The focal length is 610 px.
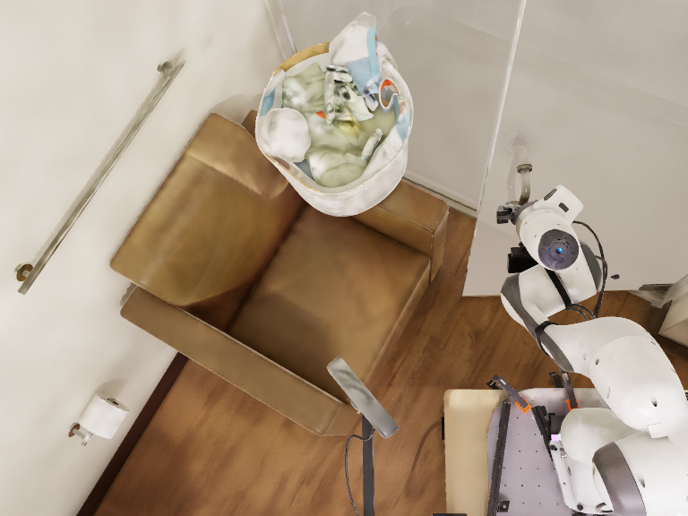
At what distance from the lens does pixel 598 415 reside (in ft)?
3.75

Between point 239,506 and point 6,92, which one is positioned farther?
point 239,506

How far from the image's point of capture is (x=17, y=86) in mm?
1213

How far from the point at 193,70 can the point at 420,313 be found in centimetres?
127.8

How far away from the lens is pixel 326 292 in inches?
79.51

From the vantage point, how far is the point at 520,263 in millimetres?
1252

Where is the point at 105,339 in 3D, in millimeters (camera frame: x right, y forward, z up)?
(-741, 1906, -254)

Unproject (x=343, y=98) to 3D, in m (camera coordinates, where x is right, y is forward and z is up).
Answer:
(-0.001, 1.569, 0.409)

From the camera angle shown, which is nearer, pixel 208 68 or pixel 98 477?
pixel 208 68

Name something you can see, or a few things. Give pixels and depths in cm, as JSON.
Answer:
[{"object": "patterned cloth", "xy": [334, 131], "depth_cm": 157.2}, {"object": "white woven basket", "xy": [355, 204], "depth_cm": 170.2}, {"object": "toilet paper roll", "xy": [101, 410], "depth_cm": 192.3}]

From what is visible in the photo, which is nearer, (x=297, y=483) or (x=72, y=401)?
(x=72, y=401)

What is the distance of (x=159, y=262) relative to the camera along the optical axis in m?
1.72

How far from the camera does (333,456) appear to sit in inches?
91.63

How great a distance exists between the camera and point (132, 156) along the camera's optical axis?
1622mm

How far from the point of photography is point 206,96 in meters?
1.80

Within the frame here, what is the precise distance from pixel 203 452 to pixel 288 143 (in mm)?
1417

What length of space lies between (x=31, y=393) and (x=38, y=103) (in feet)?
2.77

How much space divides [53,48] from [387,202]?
0.96m
